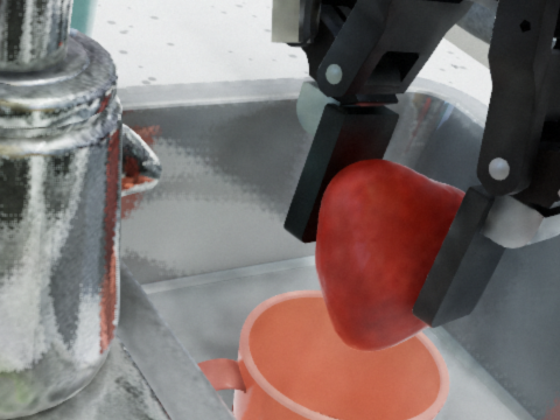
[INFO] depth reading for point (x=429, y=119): 386 millimeters
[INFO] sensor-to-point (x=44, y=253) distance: 164 millimeters
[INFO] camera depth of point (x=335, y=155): 258 millimeters
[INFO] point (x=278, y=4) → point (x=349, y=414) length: 129 millimeters
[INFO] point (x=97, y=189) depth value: 167 millimeters
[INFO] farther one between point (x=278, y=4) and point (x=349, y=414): point (x=349, y=414)
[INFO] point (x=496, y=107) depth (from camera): 225 millimeters
